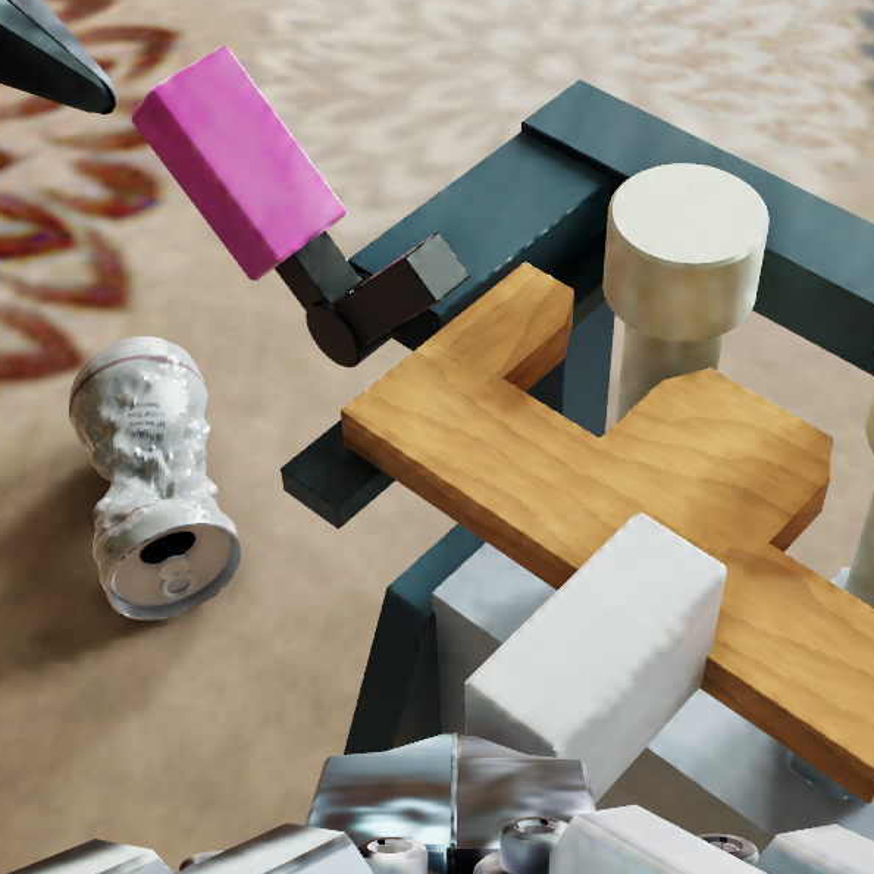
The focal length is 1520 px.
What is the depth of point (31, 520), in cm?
63.1
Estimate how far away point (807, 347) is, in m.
0.690
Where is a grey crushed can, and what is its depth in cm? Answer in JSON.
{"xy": [146, 526], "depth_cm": 56.0}
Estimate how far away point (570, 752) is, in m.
0.171
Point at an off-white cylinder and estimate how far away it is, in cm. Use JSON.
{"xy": [689, 295], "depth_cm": 22.4}
